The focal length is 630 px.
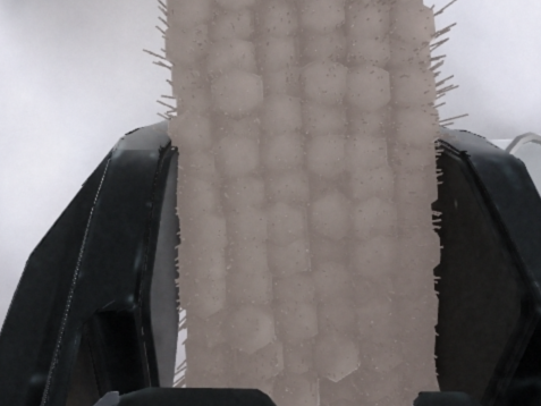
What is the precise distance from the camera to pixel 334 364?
85 millimetres

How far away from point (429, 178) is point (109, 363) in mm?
48

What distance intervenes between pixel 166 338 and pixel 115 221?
0.02 metres

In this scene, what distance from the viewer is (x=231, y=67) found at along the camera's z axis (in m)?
0.08

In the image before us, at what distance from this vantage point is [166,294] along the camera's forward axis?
2.92 inches

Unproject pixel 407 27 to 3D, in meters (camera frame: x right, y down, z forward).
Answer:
(0.018, -0.023, 0.083)

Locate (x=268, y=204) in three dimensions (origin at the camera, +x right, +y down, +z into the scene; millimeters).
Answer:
(0, 0, 84)

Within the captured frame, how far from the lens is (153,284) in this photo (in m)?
0.06

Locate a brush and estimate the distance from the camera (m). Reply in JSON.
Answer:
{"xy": [296, 133], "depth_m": 0.085}

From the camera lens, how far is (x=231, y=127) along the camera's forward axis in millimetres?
83

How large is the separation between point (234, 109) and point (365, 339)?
3.5 centimetres

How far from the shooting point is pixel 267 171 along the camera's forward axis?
86mm

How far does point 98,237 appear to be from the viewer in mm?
65

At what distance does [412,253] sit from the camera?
8.5cm

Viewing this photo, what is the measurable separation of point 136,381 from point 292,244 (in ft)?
0.10
